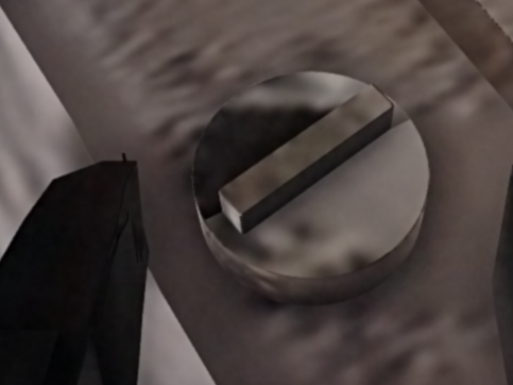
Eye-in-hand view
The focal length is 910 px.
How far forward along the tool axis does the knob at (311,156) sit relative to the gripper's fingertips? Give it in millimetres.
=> 18 millimeters
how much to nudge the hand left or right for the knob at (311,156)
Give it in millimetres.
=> 1 millimeter left
